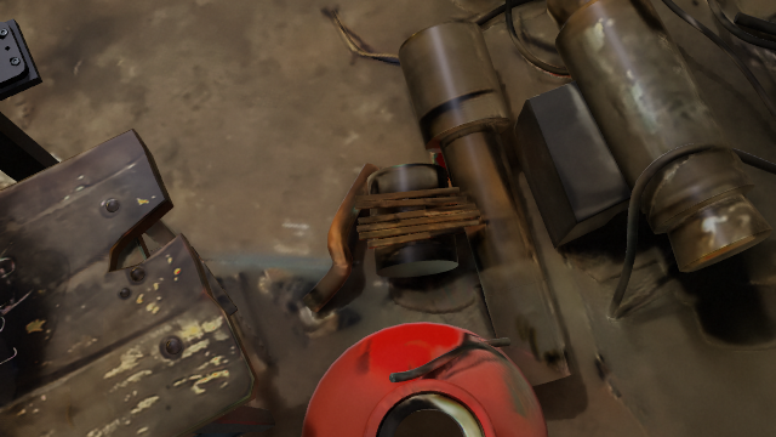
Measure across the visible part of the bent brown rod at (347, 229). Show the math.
Real span ≈ 27.0 cm
Opposite edges: (317, 311), (372, 163)
Apparent span = √((372 − 317)² + (311 − 163)²) = 158 px
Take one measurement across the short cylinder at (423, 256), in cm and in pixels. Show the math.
Real span ≈ 13.1 cm
Opposite edges: (376, 265), (457, 251)
Apparent span = √((457 − 376)² + (265 − 251)²) = 82 px
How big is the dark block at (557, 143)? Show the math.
Real span ≈ 23.9 cm
Opposite edges: (536, 96), (596, 228)
Apparent span = √((596 − 536)² + (228 − 96)²) = 145 px
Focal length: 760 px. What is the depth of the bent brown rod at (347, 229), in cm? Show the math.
Distance from the camera = focal length × real span ÷ apparent span = 760 × 27.0 ÷ 158 = 129.9 cm
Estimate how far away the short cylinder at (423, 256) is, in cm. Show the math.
Distance from the camera = focal length × real span ÷ apparent span = 760 × 13.1 ÷ 82 = 121.4 cm
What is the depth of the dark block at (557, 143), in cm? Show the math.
Distance from the camera = focal length × real span ÷ apparent span = 760 × 23.9 ÷ 145 = 125.3 cm
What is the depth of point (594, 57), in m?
1.162
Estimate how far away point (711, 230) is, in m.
1.068
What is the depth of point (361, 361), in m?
1.004
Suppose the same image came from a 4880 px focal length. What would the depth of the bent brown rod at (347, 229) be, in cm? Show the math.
Distance from the camera = focal length × real span ÷ apparent span = 4880 × 27.0 ÷ 158 = 833.9 cm
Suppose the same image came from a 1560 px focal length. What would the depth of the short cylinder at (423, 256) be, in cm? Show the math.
Distance from the camera = focal length × real span ÷ apparent span = 1560 × 13.1 ÷ 82 = 249.2 cm
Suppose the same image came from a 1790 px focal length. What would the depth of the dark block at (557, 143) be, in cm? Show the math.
Distance from the camera = focal length × real span ÷ apparent span = 1790 × 23.9 ÷ 145 = 295.0 cm
